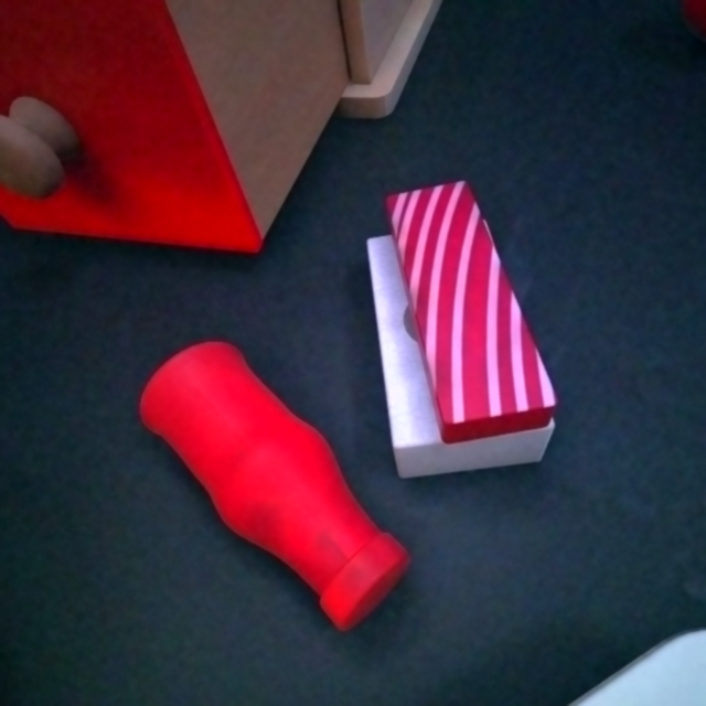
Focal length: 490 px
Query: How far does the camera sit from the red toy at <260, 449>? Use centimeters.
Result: 10.9 centimetres.
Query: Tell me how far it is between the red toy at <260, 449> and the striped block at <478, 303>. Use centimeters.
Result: 6.0 centimetres.
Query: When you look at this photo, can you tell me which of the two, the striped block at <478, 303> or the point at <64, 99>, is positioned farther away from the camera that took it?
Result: The point at <64, 99>.
